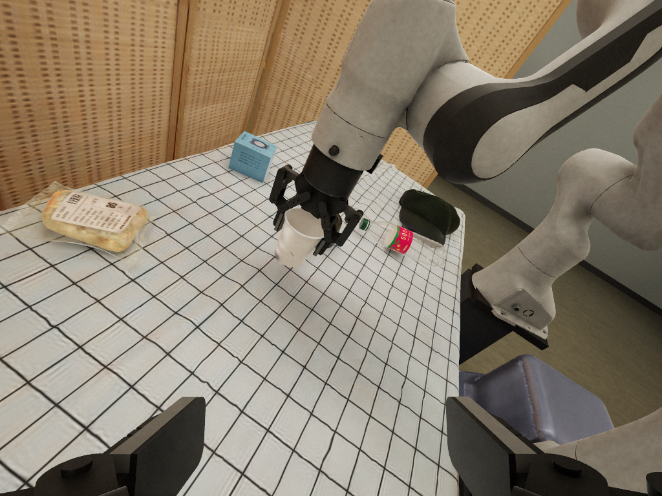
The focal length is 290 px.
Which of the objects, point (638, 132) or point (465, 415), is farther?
point (638, 132)

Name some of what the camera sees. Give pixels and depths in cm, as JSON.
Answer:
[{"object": "blue box", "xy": [247, 146], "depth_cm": 65.1}, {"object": "clear plastic bottle", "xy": [399, 237], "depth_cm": 69.6}, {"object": "clear food bag", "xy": [72, 224], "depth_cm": 38.3}, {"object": "dark green cap", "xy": [431, 214], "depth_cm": 86.7}]

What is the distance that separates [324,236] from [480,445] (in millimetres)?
373

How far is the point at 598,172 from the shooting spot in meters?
0.58

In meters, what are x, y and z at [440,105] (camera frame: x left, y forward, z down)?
(-0.108, 0.290, -0.141)

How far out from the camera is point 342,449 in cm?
36.8

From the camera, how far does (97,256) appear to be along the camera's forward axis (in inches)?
16.00

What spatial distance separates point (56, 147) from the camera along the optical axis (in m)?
0.67

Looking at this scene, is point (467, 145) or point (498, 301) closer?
point (467, 145)

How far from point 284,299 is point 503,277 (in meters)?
0.54

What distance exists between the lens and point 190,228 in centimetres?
51.1

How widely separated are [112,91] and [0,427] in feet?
2.42

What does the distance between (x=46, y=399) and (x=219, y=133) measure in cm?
114.9

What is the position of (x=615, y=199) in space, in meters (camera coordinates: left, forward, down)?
(-0.530, 0.545, -0.091)

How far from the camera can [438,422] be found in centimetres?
45.3

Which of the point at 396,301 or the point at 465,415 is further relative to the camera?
the point at 396,301

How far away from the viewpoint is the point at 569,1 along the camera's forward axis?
43.84 inches

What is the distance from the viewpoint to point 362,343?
1.631ft
